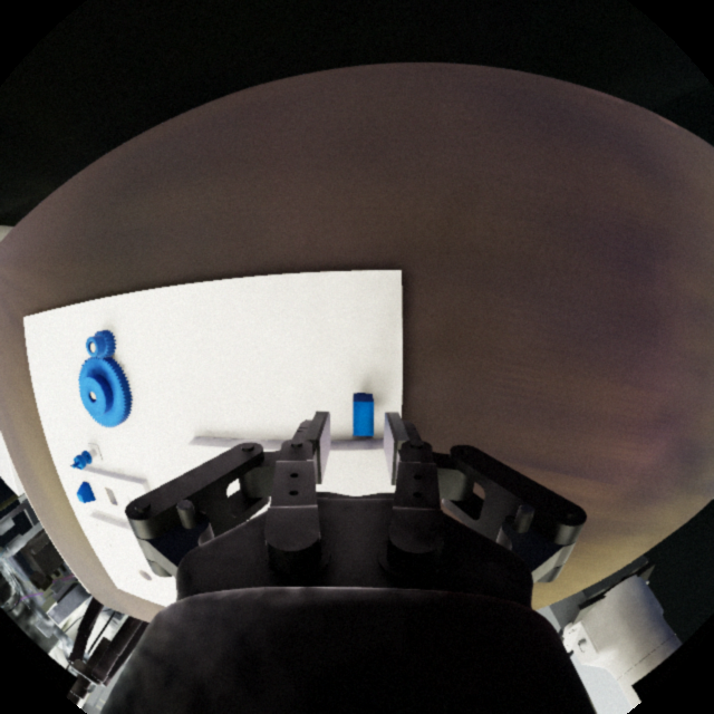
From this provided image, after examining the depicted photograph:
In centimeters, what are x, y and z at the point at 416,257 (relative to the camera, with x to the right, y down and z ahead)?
(3.8, -6.4, 18.8)

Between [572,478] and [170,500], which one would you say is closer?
[170,500]

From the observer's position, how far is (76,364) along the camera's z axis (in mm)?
196

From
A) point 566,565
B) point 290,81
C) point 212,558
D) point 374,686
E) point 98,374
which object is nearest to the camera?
point 374,686

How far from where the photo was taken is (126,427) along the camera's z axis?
20.6 centimetres

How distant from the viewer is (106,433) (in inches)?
8.18

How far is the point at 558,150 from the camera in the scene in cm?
16.9

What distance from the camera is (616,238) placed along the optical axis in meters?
0.180

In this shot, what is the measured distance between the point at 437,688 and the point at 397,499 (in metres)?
0.060

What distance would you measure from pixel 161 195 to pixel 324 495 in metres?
0.234

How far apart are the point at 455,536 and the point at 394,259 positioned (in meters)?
0.163

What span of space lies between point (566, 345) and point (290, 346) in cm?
20.1

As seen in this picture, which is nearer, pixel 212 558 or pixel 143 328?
pixel 212 558

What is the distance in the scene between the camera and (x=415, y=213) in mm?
183

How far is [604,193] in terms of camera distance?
0.174m

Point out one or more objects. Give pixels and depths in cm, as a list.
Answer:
- blue small gear [106, 341]: 18.2 cm
- blue round gear [112, 384]: 18.9 cm

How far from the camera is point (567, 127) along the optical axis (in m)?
0.164

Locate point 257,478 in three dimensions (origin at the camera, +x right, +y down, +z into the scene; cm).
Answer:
(-3.7, 4.5, 10.5)
